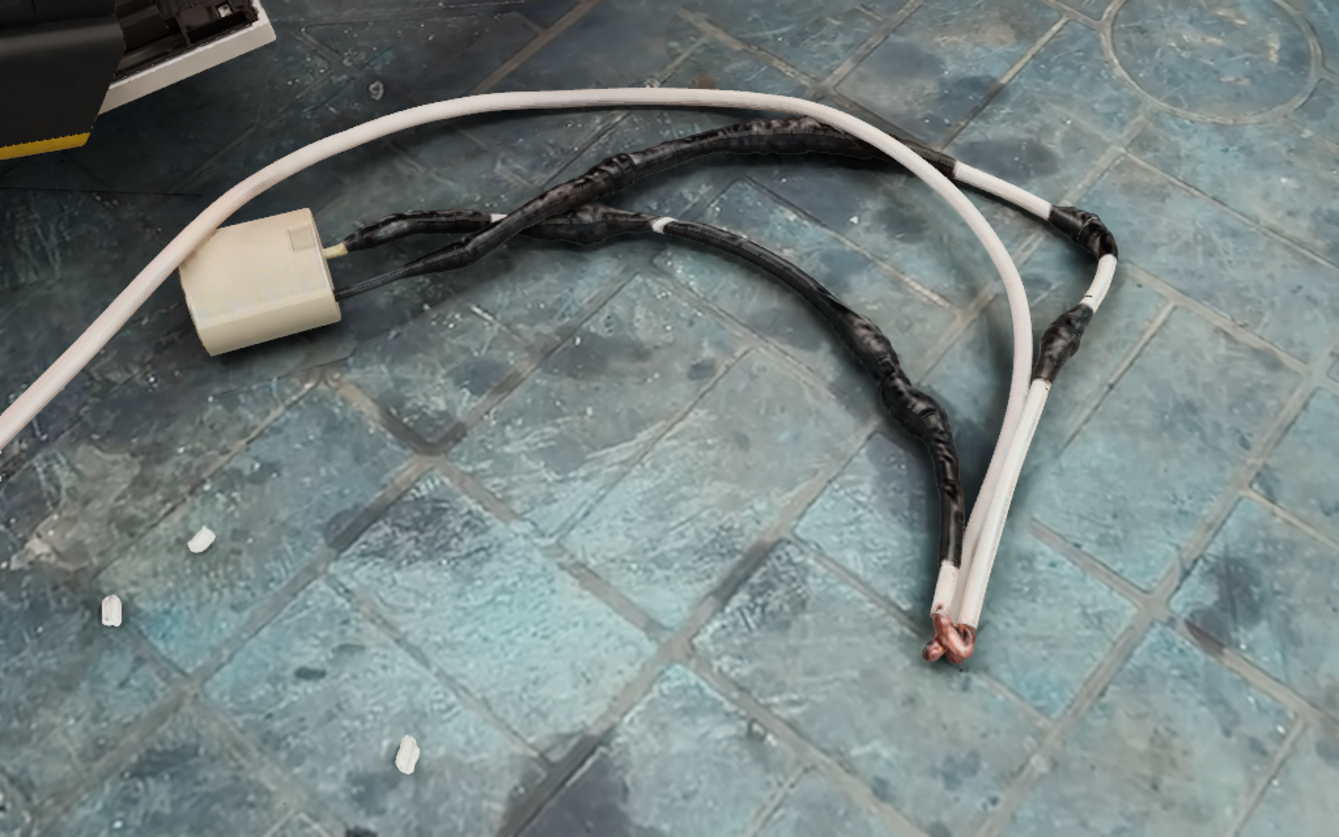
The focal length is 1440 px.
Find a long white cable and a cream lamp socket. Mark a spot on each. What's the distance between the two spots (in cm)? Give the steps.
Long white cable: pixel (1021, 372), depth ≈ 40.4 cm
Cream lamp socket: pixel (258, 287), depth ≈ 40.3 cm
Gap across the image ≈ 21.5 cm
Depth gap = 40.4 - 40.3 = 0.1 cm
Straight-line distance = sqrt(gap across the image^2 + depth gap^2) = sqrt(21.5^2 + 0.1^2) = 21.5 cm
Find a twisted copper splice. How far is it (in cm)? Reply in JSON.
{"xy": [942, 636], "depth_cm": 36.7}
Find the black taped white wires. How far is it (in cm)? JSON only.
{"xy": [579, 222], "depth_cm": 43.7}
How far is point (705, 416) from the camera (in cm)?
41.4
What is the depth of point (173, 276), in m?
0.443
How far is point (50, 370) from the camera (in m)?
0.352
